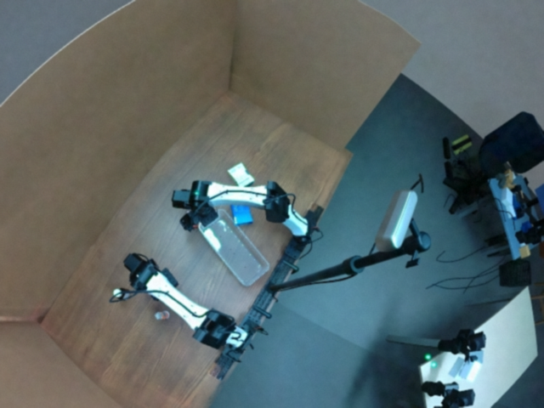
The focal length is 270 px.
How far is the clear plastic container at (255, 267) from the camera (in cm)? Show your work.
True span ≈ 13.8 cm
Opposite edges: (220, 258), (246, 236)
Span in pixels = √((246 - 220)² + (258 - 236)²) = 34 px
Distance = focal length · true span / span in pixels = 270 · 13.8 / 34 = 109.6 cm
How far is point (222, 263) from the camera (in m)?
1.13
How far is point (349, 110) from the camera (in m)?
1.19
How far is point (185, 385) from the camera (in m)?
0.91
